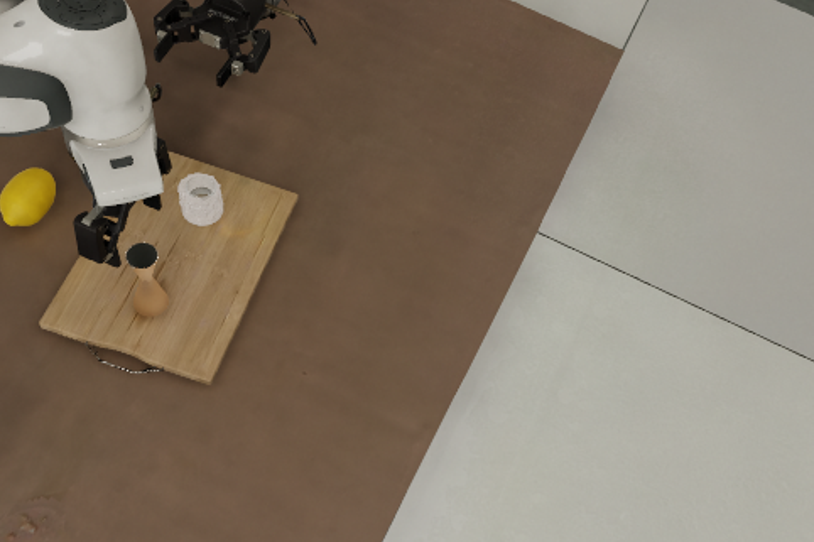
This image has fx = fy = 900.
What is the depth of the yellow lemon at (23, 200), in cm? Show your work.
True size ≈ 8.9 cm
Endpoints: (4, 221), (50, 174)
Apparent size = √((50 - 4)² + (221 - 174)²) = 66 px
Depth = focal length × true size / apparent size = 900 × 8.9 / 66 = 121.4 cm
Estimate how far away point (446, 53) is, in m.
1.555
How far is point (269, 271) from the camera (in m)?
1.279
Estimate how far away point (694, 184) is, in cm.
148.4
